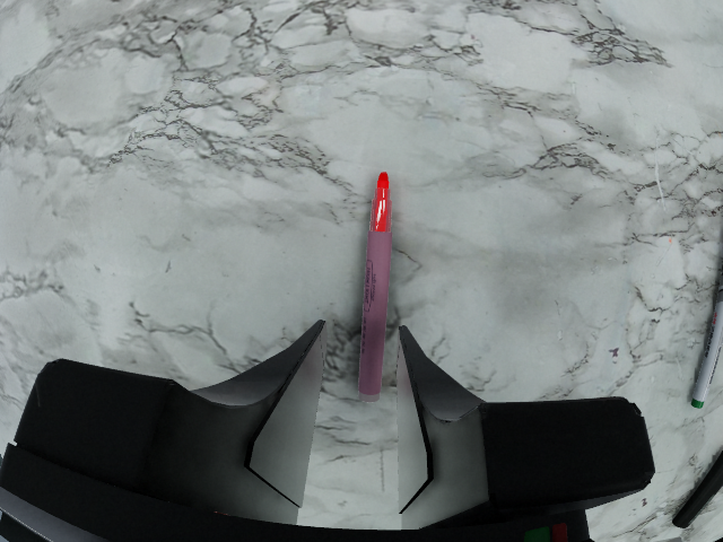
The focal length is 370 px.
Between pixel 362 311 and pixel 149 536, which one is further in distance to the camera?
pixel 362 311

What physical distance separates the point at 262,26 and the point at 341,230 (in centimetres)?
11.5

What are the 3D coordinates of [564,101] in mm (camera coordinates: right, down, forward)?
(99, -83, 151)

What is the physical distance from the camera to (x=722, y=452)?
0.524 ft

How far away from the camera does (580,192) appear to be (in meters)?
0.16

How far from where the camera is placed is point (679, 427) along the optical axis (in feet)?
0.54

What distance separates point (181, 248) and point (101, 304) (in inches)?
2.80

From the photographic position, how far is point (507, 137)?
15.6 cm

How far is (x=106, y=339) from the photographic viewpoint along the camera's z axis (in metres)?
0.19

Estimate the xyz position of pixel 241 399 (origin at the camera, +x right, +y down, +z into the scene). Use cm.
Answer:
(-2.2, 2.3, 6.3)

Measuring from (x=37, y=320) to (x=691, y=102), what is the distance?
1.458 feet

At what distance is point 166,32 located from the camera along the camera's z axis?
6.36 inches

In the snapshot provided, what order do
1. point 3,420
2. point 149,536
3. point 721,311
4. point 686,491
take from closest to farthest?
point 149,536 → point 721,311 → point 686,491 → point 3,420

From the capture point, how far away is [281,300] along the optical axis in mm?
175

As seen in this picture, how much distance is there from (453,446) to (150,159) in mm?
197

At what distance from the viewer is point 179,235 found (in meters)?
0.17

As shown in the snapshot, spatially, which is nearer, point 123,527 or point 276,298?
point 123,527
